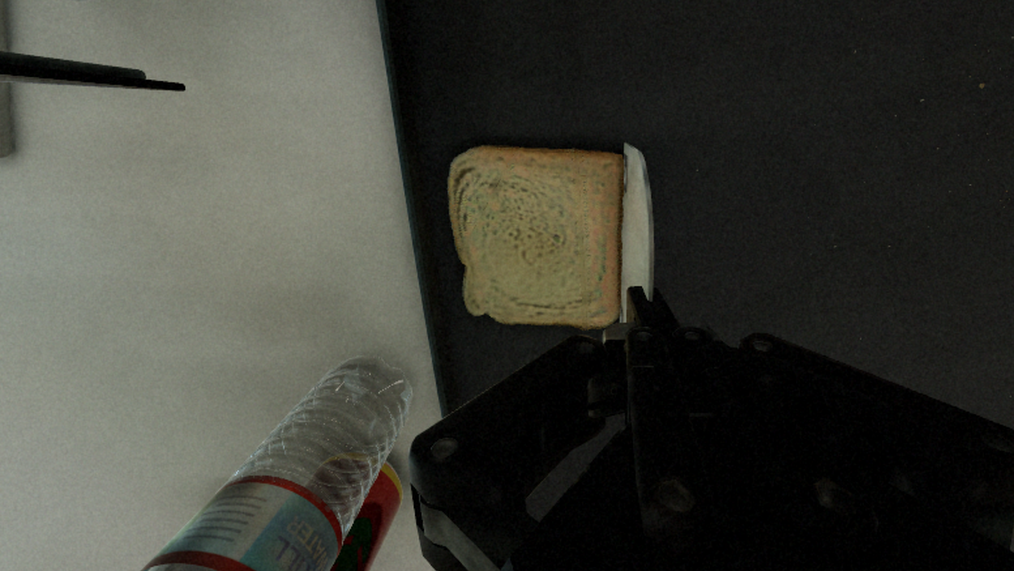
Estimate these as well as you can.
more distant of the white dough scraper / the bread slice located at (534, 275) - The bread slice.
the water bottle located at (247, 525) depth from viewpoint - 16.0 centimeters.
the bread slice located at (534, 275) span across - 6.8 centimeters.
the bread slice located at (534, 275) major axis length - 10.3 centimeters.
